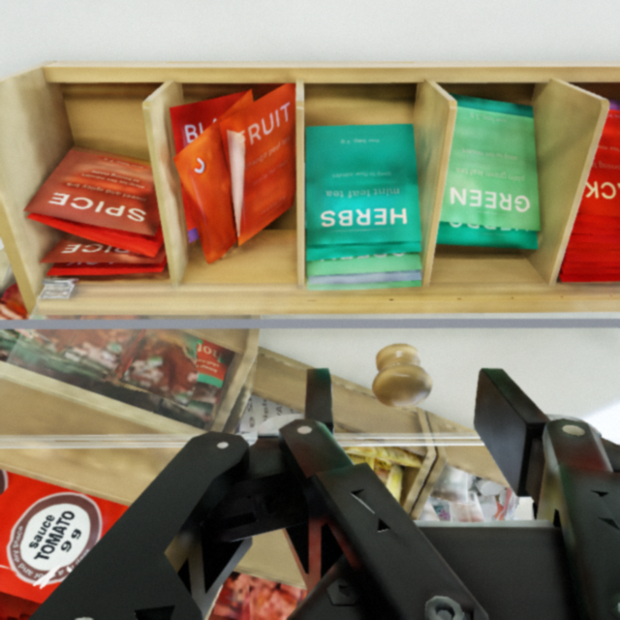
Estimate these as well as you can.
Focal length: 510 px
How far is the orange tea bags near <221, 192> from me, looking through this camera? 280 millimetres.
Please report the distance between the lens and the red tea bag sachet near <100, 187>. 280 millimetres or so.
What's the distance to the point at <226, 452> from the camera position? Estimated at 110 millimetres.
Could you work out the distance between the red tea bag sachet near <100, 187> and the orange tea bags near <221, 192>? Straight line: 66 millimetres.
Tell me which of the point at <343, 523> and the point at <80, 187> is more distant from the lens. The point at <80, 187> sits farther back.
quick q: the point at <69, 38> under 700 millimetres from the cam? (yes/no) yes
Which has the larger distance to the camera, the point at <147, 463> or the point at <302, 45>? That's the point at <302, 45>.
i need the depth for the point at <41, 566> The camera is 215 millimetres from the point at <41, 566>.
